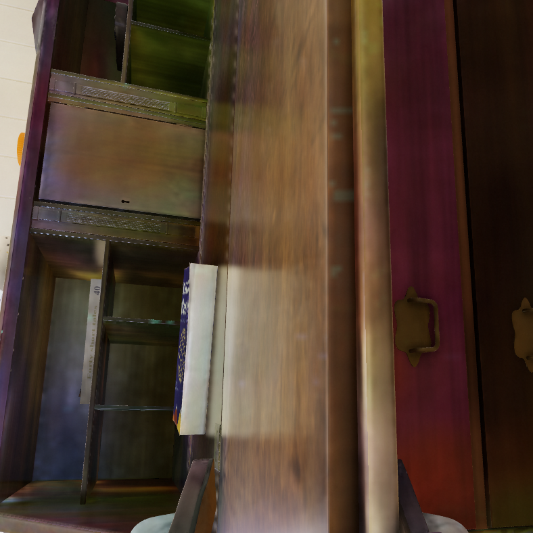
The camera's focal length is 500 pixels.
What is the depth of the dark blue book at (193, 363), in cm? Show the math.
Real span ≈ 18.9 cm
Edges: (188, 434), (201, 263)
Apparent span = √((201 - 188)² + (434 - 263)²) = 171 px
Depth = focal length · real span / apparent span = 500 · 18.9 / 171 = 55.3 cm
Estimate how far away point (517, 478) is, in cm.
54.5
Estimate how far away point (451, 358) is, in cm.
55.1
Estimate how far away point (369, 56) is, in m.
0.17
